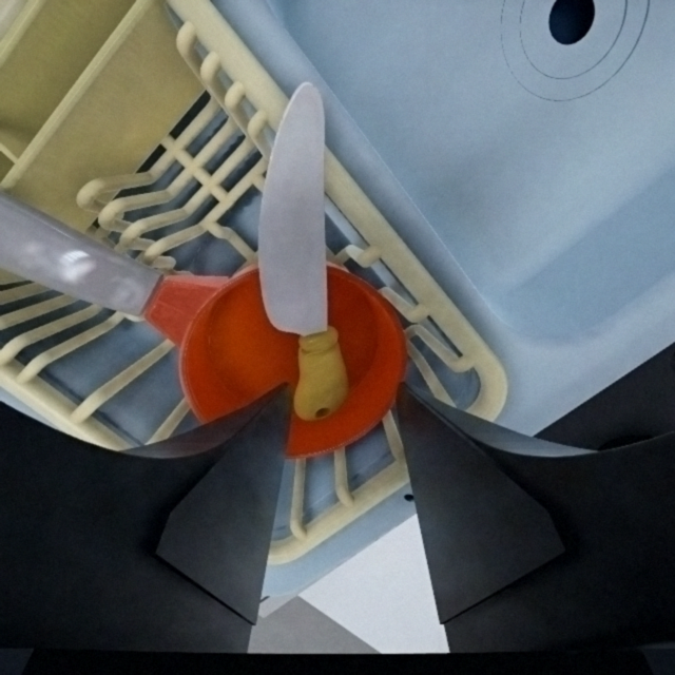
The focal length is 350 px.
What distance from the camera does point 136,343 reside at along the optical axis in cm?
17.3

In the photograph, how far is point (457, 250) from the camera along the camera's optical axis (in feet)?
0.552

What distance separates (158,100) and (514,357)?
0.148m

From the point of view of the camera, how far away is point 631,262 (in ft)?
0.451

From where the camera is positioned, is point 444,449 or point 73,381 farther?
point 73,381

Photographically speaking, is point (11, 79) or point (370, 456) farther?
point (370, 456)

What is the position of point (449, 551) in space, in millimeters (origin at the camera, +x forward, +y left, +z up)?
(80, -26, -49)

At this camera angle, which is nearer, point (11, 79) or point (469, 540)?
point (469, 540)

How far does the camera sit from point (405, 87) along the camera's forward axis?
14.9 centimetres

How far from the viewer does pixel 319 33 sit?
0.463ft

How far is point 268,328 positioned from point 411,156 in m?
0.101

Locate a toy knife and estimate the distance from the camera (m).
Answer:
[301, 305], 0.124 m

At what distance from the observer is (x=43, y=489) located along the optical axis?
26mm

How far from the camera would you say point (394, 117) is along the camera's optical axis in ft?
0.500

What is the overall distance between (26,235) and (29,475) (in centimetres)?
10.4

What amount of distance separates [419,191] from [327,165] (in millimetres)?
77

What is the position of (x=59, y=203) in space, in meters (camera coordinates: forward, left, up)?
(0.117, 0.093, 0.045)

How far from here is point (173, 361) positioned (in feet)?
0.596
